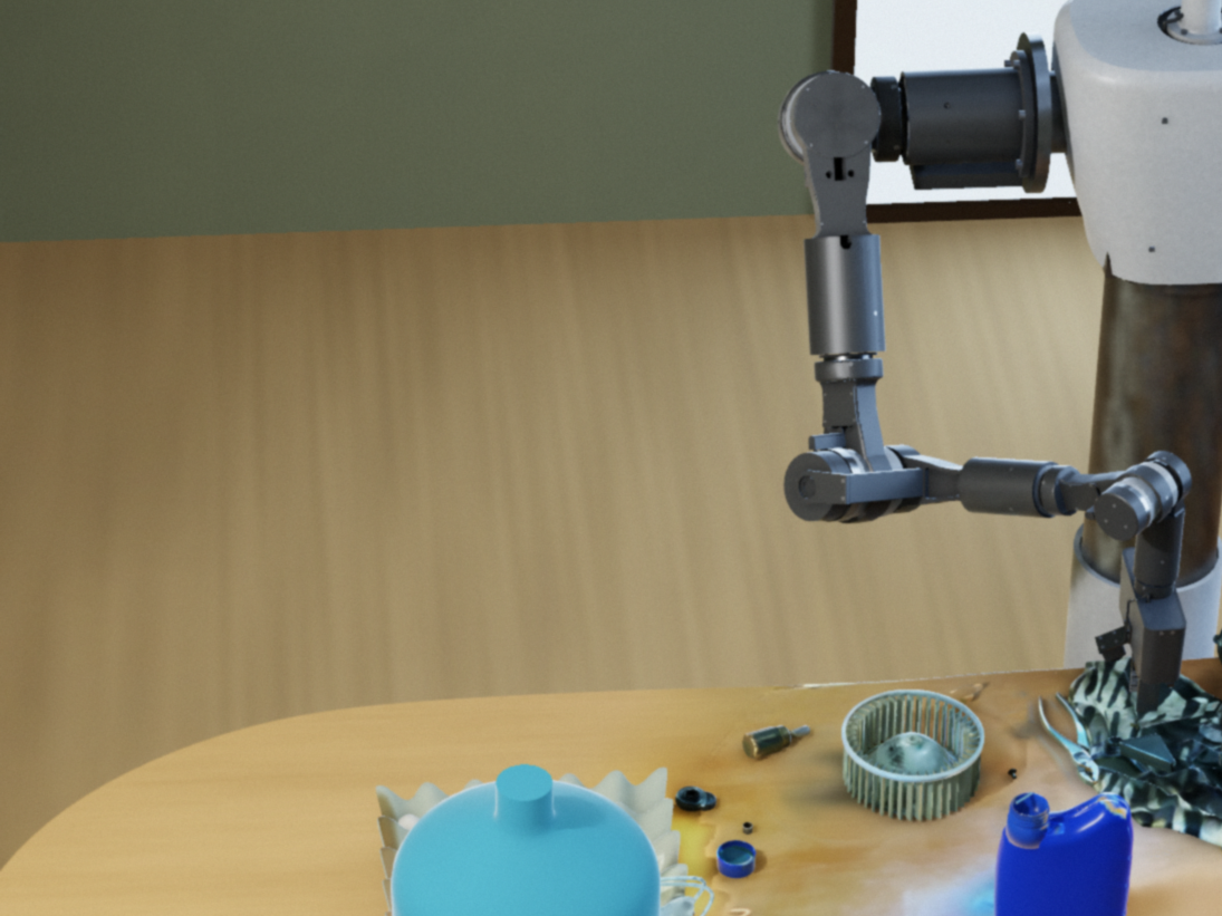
(1) the grey blower wheel how wide
1. 15 centimetres 2. 54 centimetres 3. 28 centimetres 4. 103 centimetres
Solution: 1. 15 centimetres
(2) Tell me the distance from the viewpoint to the grey blower wheel.
1. 457 centimetres 2. 920 centimetres
Solution: 1. 457 centimetres
(3) i need the depth for the blue oil bottle at x=1077, y=897
1. 748 centimetres 2. 1297 centimetres 3. 431 centimetres
Solution: 3. 431 centimetres
